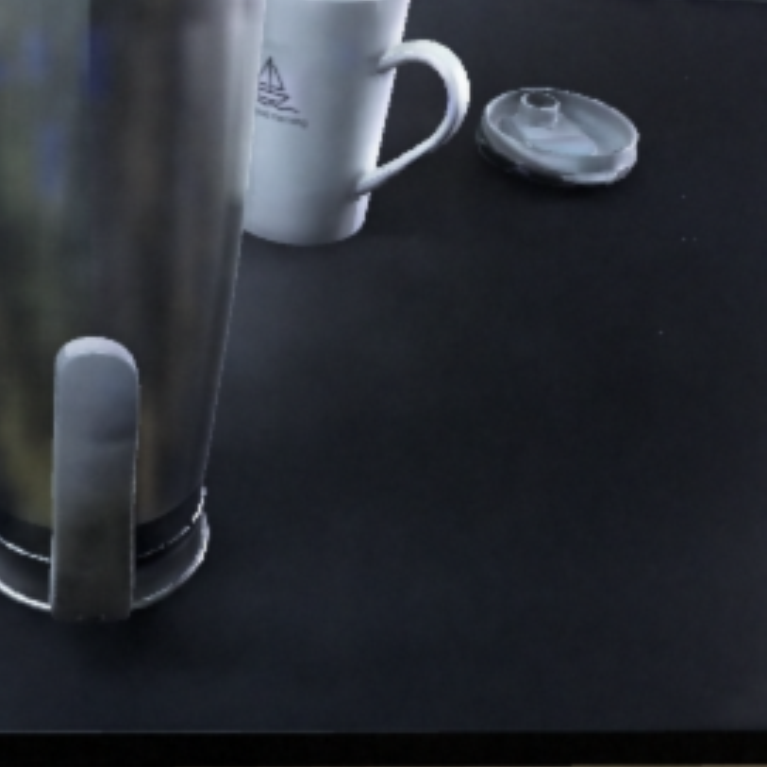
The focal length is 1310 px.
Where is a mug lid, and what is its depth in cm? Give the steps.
Pixel: (578, 123)
Edges: (478, 122), (636, 153)
Span in pixels = √((636 - 478)² + (153 - 122)²) = 161 px
Actual span ≈ 8.8 cm
Distance = focal length × actual span / span in pixels = 1310 × 8.8 / 161 = 71.6 cm
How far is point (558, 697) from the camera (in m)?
0.426
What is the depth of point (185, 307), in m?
0.370
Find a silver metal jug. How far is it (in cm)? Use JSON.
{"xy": [41, 108], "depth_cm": 31.8}
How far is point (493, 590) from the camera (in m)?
0.463
